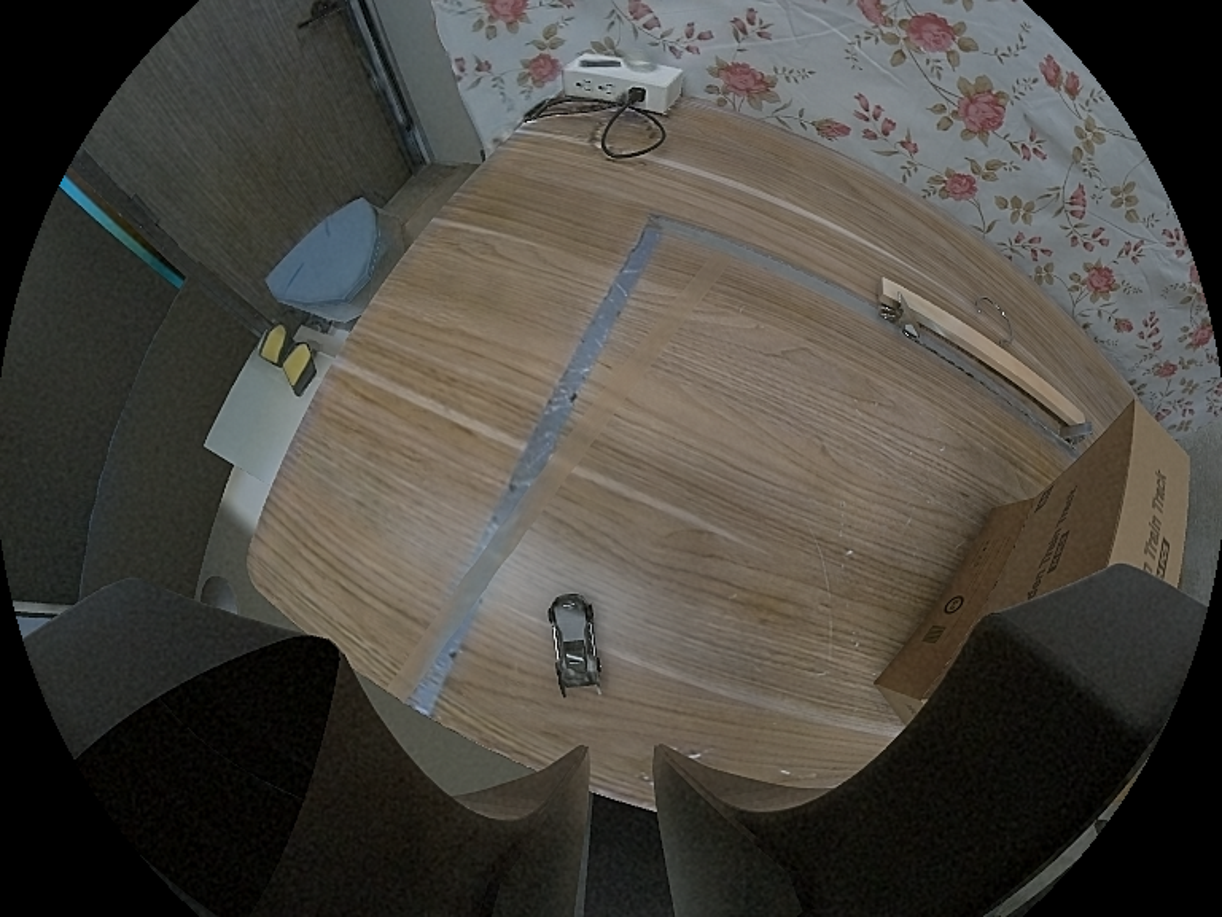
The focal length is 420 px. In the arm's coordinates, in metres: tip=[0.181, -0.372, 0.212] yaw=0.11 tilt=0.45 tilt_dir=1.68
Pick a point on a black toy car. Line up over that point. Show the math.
Black toy car: pixel (579, 664)
Going straight down, the gripper lands at: (614, 641)
Offset right in the picture ≈ -0.023 m
Offset up in the picture ≈ -0.013 m
Picture right, in the arm's axes = (cos(yaw), sin(yaw)) = (cos(0.11), sin(0.11)) = (0.994, 0.110)
Picture up, in the arm's axes = (-sin(yaw), cos(yaw)) = (-0.110, 0.994)
Move = offset right × picture right + offset up × picture up = -0.023 × (0.994, 0.110) + (-0.013) × (-0.110, 0.994) = (-0.021, -0.015) m
Target = tip + move = (0.181, -0.372) + (-0.021, -0.015) = (0.160, -0.387) m
Length of the move = √((-0.021)² + (-0.015)²) = 0.026 m
Lined up already (within 0.02 m)? 0.026 ≥ 0.02, so no
